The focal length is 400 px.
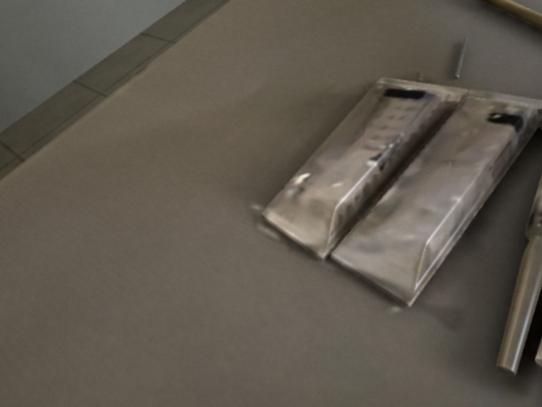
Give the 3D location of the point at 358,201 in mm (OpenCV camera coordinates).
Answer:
(36, -1, 161)

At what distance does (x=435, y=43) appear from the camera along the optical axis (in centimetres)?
22.3

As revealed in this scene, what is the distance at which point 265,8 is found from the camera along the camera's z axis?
298 millimetres

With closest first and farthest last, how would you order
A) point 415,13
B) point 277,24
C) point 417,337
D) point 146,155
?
point 417,337
point 146,155
point 415,13
point 277,24

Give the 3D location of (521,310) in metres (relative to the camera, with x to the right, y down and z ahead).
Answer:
(0.075, 0.032, 0.119)

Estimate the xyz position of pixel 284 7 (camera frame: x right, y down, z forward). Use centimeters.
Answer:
(1.0, -14.5, 29.2)

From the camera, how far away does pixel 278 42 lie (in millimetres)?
263

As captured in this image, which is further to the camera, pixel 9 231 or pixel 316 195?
pixel 9 231

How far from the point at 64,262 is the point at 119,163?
6.3 centimetres

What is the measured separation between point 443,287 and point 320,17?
20.7cm

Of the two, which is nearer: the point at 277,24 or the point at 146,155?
the point at 146,155

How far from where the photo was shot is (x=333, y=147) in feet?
0.569

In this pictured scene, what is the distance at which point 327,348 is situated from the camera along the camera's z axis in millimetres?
133

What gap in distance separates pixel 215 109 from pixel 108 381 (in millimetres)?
152

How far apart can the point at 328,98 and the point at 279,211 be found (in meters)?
0.080

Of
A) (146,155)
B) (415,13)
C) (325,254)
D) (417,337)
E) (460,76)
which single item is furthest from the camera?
(415,13)

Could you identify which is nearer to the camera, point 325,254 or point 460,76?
point 325,254

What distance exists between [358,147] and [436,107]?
4.4 centimetres

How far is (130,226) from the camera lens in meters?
0.190

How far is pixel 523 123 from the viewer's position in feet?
0.531

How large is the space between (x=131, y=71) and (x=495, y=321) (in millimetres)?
2031

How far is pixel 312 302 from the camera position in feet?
0.474

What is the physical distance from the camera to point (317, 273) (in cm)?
15.1
